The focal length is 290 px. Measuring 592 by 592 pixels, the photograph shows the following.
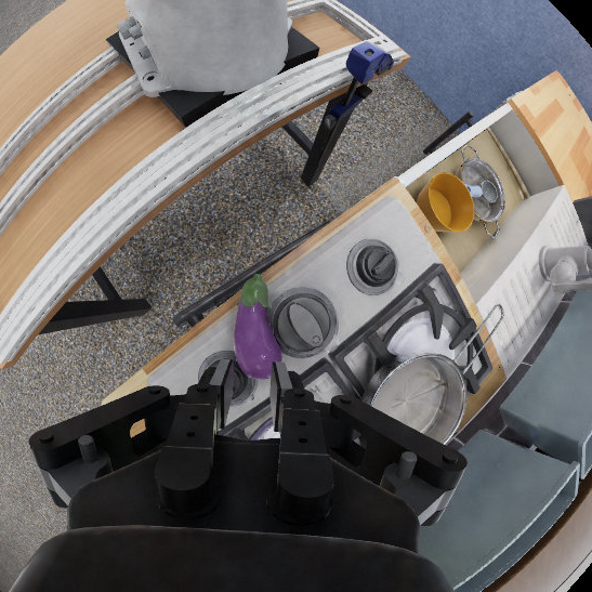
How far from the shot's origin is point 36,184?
206 mm

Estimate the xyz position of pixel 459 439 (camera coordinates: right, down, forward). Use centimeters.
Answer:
(19.1, 15.9, 26.3)

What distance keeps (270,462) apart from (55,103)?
408mm

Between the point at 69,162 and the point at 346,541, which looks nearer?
the point at 346,541

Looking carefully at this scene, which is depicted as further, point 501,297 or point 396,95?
point 396,95

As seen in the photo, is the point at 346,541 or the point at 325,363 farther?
the point at 325,363

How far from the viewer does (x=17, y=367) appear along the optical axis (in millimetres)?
655

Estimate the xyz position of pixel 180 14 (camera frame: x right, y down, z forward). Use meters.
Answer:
(-0.076, -0.210, 0.126)

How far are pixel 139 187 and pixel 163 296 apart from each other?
22.83 inches

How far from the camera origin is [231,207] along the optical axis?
2.492 feet

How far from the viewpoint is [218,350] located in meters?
0.228

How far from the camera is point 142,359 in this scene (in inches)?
28.61

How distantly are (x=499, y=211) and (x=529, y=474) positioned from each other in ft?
1.217

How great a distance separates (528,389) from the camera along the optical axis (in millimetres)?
214

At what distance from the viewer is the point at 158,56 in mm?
165

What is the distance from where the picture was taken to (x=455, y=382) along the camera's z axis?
21.8 centimetres

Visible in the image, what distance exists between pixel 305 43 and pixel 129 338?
803 mm
